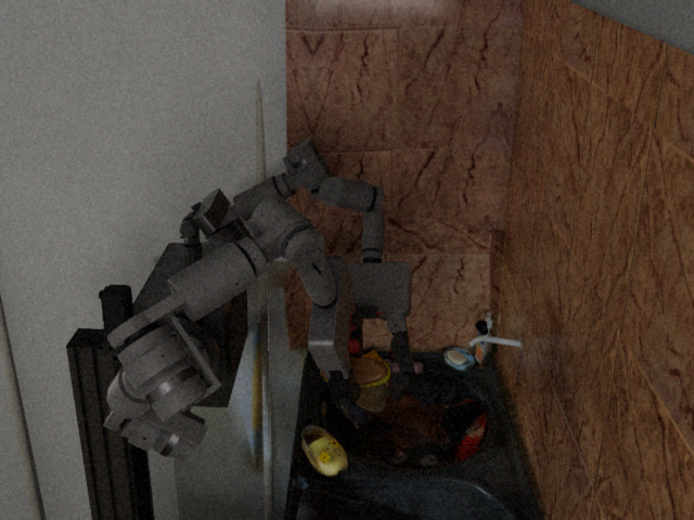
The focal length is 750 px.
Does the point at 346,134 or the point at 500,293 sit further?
the point at 500,293

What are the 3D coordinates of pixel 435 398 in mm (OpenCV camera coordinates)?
(260, 407, 2222)

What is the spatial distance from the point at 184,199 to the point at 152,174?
0.11 meters

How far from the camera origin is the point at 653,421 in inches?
40.94

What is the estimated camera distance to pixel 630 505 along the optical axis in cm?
113.0

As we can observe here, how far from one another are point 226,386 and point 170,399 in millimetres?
577

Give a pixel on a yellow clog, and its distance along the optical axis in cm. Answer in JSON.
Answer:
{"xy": [319, 439], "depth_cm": 187.1}

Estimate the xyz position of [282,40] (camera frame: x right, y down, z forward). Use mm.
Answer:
(-167, -568, 1954)

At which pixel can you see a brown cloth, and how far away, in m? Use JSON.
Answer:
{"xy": [408, 412], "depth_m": 2.173}

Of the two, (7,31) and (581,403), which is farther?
(7,31)

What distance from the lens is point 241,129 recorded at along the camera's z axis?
206.2cm

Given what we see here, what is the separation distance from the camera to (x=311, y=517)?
169.9 centimetres

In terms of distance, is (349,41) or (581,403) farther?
(349,41)

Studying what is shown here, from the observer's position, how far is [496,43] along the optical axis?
6.358 feet

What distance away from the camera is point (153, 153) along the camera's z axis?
209.8 cm

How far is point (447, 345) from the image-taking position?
2.35m

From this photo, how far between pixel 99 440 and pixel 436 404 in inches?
37.26

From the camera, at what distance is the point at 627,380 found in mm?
1144

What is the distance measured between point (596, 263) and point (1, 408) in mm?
2042
